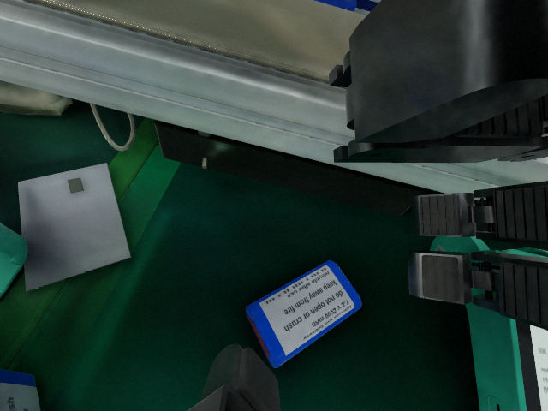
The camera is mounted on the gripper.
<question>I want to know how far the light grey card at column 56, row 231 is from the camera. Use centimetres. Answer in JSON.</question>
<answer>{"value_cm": 16.2}</answer>
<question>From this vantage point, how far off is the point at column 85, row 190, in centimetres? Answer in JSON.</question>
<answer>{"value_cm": 18.1}</answer>
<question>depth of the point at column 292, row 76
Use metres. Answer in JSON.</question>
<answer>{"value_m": 0.164}</answer>
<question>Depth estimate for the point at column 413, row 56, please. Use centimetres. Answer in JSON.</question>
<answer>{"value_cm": 3.9}</answer>
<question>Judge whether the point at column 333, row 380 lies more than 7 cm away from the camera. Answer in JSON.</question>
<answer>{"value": true}</answer>
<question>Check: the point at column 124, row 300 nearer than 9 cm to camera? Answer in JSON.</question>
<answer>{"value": false}</answer>
